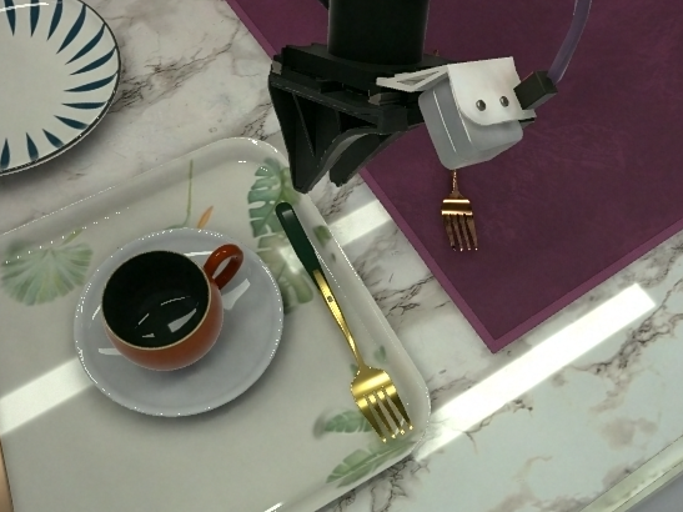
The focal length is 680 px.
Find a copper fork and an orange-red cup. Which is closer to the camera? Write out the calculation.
Copper fork: pixel (447, 207), depth ~ 58.8 cm
Orange-red cup: pixel (151, 321), depth ~ 51.9 cm
Compare the depths: 51.9 < 58.8
Closer to the camera: orange-red cup
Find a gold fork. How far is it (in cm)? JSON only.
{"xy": [291, 224], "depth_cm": 56.7}
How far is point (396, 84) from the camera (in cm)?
35.2
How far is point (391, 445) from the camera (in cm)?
50.7
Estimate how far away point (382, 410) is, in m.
0.517
